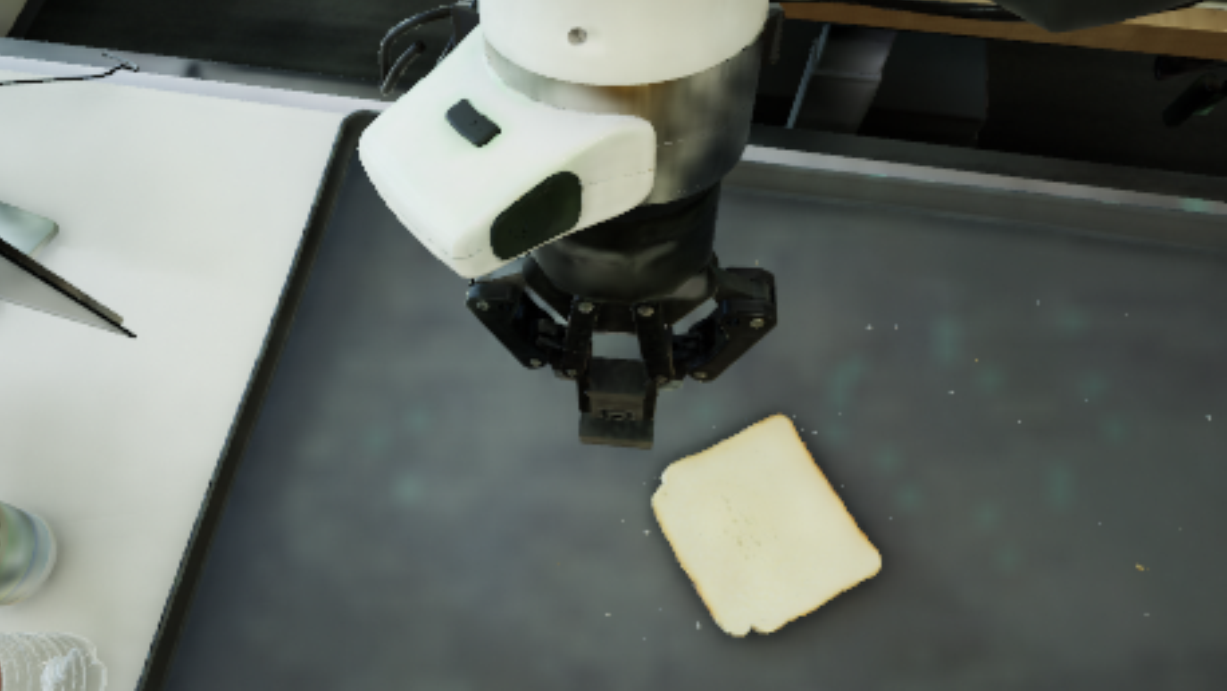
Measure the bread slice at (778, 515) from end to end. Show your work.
Actual size ≈ 9.9 cm
Edges: (686, 570), (830, 486)
Size in the image = √((830 − 686)² + (570 − 486)²) = 167 px
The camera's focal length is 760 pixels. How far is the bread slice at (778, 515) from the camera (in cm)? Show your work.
Distance from the camera = focal length × actual size ÷ size in the image = 760 × 9.9 ÷ 167 = 45.1 cm
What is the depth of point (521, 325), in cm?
35.8
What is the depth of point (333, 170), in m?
0.56
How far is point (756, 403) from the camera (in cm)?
48.5
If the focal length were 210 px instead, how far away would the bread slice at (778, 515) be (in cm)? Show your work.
Distance from the camera = focal length × actual size ÷ size in the image = 210 × 9.9 ÷ 167 = 12.4 cm
